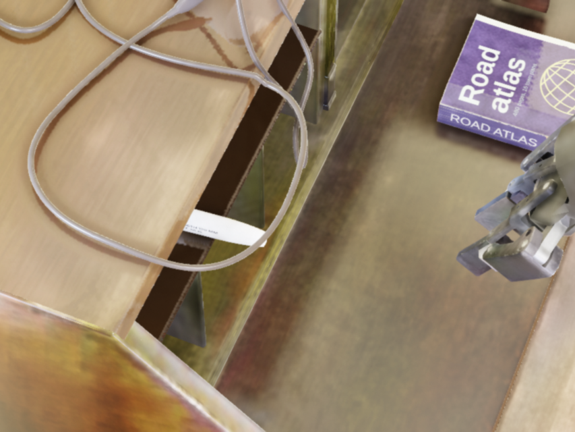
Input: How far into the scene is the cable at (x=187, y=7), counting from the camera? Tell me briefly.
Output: Maybe 4.1 ft.
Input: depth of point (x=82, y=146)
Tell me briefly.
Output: Roughly 4.0 ft from the viewpoint.
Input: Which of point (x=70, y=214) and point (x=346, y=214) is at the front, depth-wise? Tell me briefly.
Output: Point (x=70, y=214), it seems.
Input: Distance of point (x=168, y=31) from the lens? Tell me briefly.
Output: Roughly 4.1 ft.
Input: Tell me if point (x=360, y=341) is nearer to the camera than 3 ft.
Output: No.
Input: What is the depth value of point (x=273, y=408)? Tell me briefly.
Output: Estimated at 4.5 ft.
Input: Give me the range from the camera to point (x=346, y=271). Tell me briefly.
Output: It's 4.8 ft away.
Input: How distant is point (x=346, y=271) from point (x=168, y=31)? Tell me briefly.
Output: Roughly 1.0 ft.
